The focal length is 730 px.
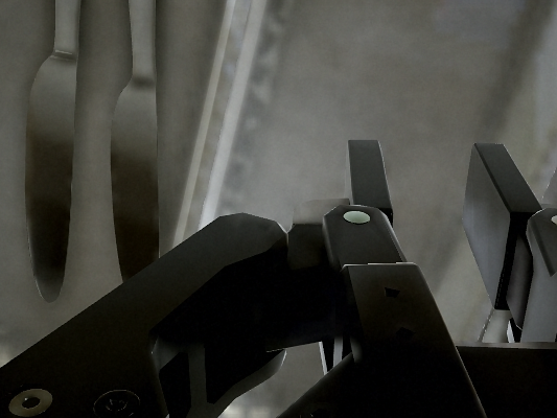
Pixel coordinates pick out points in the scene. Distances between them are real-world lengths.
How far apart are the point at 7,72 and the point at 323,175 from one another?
0.135 meters

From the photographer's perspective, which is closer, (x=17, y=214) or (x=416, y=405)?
(x=416, y=405)

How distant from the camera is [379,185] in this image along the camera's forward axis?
143 mm

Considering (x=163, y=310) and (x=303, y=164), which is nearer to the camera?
(x=163, y=310)

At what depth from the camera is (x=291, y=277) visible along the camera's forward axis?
0.396 feet

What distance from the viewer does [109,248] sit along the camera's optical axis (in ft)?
1.086

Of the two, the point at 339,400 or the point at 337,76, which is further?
the point at 337,76

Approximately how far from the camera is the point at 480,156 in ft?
0.519

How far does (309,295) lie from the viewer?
0.406 ft

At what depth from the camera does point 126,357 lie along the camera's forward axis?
9.2 cm

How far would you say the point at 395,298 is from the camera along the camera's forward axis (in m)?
0.096

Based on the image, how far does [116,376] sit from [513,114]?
0.231 metres

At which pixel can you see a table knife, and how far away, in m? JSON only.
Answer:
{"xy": [130, 121], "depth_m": 0.302}

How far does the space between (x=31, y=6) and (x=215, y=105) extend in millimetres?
92

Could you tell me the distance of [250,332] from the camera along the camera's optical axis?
125mm

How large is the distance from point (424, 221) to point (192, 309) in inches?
8.92

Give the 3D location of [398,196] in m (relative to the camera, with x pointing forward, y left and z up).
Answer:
(0.313, -0.052, 0.005)

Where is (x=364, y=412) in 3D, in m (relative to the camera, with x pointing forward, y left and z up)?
(0.087, -0.010, -0.024)
